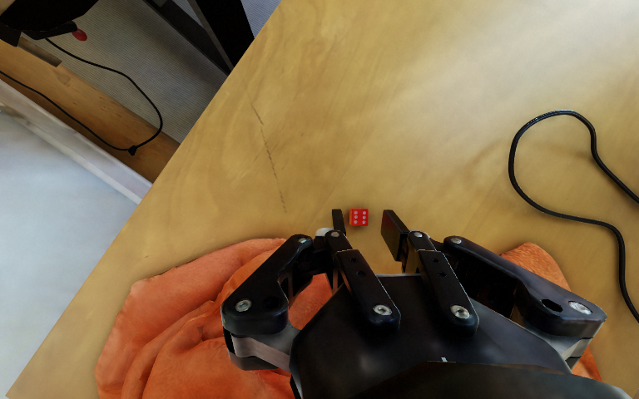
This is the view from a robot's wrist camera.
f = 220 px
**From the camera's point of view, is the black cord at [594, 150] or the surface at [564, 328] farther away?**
That would be the black cord at [594, 150].

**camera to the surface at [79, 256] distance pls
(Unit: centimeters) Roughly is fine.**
It's 45 cm away.

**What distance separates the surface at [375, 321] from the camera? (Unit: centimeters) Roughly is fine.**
Depth: 7 cm.

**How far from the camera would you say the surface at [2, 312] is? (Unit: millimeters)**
That's 294 mm.

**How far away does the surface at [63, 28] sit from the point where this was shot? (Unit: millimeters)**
380 mm or so.

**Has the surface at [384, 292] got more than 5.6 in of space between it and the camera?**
no

